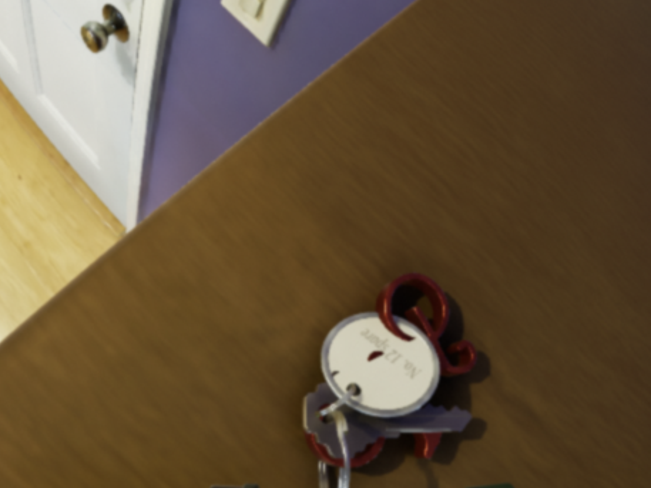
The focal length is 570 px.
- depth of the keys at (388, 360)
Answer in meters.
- 0.146 meters
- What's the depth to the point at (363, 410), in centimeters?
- 13.5 centimeters
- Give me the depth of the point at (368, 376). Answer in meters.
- 0.142 meters
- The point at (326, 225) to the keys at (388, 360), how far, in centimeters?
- 4.2 centimeters
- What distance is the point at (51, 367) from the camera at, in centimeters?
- 12.5 centimeters
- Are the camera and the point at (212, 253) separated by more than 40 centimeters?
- No
